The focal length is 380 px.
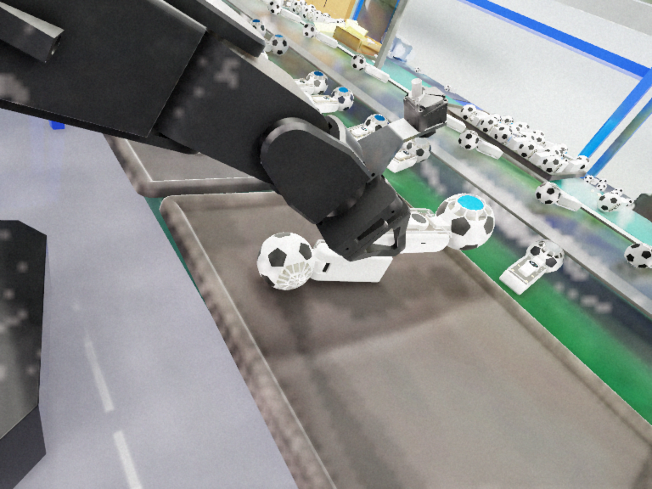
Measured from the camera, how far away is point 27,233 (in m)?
0.97

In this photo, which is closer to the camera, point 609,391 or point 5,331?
point 609,391

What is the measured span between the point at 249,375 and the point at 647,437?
487mm

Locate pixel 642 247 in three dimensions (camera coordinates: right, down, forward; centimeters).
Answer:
(77.9, 0.7, 93.2)

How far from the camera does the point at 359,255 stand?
31.9cm

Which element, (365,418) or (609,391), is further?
(609,391)

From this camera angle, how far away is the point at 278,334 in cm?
38.2

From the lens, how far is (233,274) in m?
0.42

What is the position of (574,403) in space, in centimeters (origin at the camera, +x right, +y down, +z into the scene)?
(30.4, 19.5, 46.3)

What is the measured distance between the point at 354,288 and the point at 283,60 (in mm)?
1064

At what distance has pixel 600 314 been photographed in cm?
69.3

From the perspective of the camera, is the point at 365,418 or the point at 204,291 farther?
the point at 204,291

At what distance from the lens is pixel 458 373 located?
1.417 ft

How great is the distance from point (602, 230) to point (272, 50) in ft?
3.85

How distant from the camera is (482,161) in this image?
1206 mm

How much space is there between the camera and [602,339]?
628 mm

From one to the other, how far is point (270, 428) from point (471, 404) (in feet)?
0.73

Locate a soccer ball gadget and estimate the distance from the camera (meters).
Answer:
[473, 138], 1.206 meters
